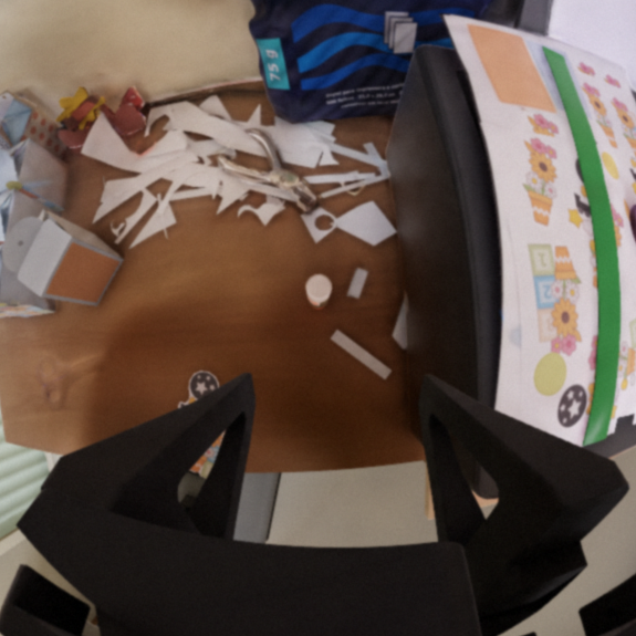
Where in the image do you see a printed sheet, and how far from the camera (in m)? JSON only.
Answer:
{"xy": [529, 251], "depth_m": 0.149}

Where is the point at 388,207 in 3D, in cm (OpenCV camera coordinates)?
(7.2, -11.4, 31.4)

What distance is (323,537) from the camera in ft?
3.77

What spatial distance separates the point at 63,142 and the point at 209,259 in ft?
1.01

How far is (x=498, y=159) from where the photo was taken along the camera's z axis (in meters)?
0.15

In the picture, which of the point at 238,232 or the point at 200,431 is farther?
the point at 238,232

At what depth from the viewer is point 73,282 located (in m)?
0.25

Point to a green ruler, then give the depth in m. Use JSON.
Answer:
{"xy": [569, 97], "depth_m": 0.151}

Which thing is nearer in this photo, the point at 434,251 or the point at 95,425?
the point at 434,251

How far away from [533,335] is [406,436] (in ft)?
0.62

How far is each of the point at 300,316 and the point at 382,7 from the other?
1.030ft

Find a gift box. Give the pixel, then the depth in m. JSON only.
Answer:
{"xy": [53, 247], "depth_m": 0.211}

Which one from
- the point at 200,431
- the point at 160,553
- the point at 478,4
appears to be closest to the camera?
the point at 160,553

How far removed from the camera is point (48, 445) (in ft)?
0.96

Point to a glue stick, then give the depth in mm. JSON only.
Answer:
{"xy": [318, 299], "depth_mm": 224}

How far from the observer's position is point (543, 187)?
15.1 centimetres

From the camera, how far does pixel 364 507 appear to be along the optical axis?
116.1 cm

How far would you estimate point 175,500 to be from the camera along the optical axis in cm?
5.4

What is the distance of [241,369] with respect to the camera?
302 millimetres

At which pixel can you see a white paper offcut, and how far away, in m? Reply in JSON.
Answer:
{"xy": [163, 223], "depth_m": 0.309}

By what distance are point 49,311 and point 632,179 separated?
59.6cm

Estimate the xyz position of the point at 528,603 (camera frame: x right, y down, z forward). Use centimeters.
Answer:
(5.4, 7.4, 4.7)
